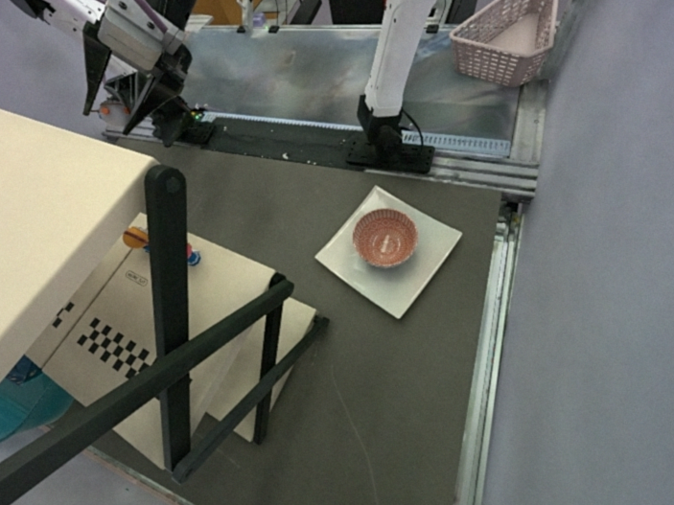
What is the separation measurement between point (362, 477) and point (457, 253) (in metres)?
0.42

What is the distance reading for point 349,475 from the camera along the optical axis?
471mm

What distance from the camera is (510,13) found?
77.0 cm

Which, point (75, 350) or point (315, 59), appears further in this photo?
point (315, 59)

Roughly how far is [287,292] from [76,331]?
295 millimetres

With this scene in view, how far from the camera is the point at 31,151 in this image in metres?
0.25

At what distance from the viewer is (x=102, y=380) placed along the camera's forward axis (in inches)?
14.69

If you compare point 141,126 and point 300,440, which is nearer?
point 300,440

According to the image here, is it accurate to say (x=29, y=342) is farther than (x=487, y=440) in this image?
No

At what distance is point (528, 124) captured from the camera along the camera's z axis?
675 mm

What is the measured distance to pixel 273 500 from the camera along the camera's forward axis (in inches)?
18.84

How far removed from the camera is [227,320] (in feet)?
0.99

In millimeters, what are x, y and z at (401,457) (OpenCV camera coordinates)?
(101, 322, 466)

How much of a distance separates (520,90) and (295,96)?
1.900ft

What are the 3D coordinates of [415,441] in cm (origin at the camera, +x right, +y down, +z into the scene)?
(12.5, 29.9, 47.1)

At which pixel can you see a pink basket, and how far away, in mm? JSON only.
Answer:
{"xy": [517, 65], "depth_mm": 663}

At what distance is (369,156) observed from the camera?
2.310 feet

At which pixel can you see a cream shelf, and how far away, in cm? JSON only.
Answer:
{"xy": [130, 364], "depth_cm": 37.5}

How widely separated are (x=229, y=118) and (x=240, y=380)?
714mm
